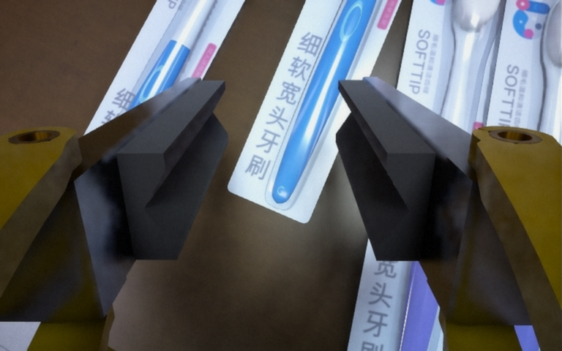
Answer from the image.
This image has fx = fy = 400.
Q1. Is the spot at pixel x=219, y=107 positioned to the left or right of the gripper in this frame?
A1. left

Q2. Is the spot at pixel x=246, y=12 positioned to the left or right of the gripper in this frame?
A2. left

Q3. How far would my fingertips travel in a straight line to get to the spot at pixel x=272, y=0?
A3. approximately 9.3 centimetres

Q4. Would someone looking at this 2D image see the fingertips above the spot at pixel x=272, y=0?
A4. no

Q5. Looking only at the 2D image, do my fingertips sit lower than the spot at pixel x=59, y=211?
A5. no

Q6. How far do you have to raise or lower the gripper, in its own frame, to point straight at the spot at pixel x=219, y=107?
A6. 1.4 centimetres down

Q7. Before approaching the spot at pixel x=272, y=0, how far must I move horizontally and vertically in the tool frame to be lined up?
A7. 0.6 centimetres left and 3.4 centimetres up

